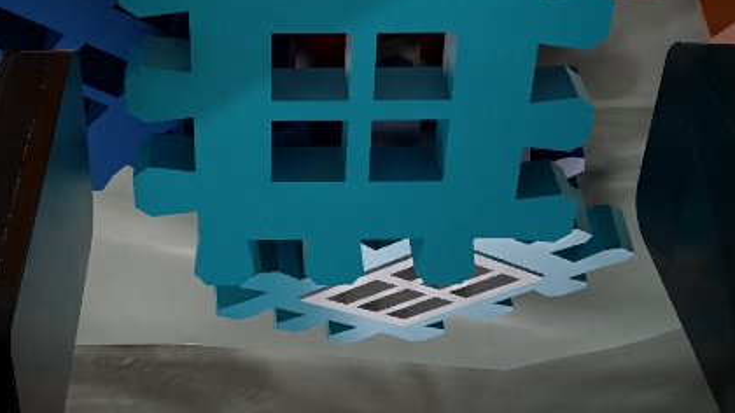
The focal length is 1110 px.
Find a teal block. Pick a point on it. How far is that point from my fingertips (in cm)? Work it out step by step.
Where the fingertips would meet: pixel (364, 110), depth ≈ 11.1 cm
Teal block: pixel (244, 200), depth ≈ 12.0 cm
Forward = object depth - fingertip depth = 12.0 - 11.1 = 0.9 cm
Right of the fingertips ≈ -1.2 cm
Down from the fingertips ≈ 1.0 cm
Total distance = √(forward² + right² + down²) = √(0.9² + (-1.2)² + 1.0²) = 1.8 cm
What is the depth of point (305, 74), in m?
0.118
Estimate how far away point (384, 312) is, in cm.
16.1
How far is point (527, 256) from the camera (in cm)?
14.8
